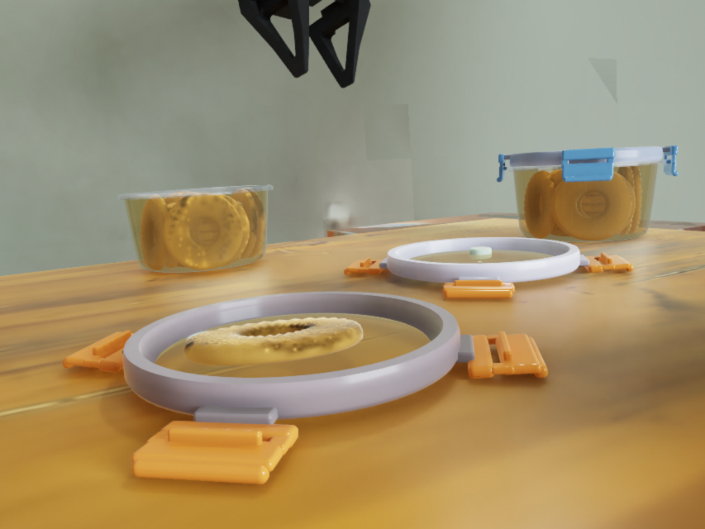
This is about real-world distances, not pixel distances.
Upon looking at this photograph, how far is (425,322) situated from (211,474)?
0.393ft

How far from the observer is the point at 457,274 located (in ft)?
1.043

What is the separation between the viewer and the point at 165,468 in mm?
130

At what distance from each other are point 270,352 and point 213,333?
0.043 meters

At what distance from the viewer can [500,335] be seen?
0.669 ft

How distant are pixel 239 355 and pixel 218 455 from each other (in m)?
0.045

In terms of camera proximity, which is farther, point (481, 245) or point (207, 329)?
point (481, 245)

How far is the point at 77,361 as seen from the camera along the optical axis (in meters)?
0.208

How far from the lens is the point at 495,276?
1.027 feet

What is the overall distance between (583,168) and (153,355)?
350mm

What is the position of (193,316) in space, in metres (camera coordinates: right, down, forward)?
(-0.067, 0.022, 0.239)

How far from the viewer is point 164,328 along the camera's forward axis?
223mm

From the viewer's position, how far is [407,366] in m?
0.165

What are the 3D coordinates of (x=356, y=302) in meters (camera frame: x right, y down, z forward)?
(0.002, 0.017, 0.257)

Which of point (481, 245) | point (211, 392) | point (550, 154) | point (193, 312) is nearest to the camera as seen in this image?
point (211, 392)

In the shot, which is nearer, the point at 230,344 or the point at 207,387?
the point at 207,387

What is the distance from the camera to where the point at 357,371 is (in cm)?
15.9

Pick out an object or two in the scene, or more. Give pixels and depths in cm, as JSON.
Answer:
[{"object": "clear lid", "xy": [502, 256], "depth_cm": 38.6}, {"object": "clear biscuit container", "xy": [181, 228], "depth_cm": 39.7}, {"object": "ring biscuit", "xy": [289, 346], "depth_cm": 17.3}]
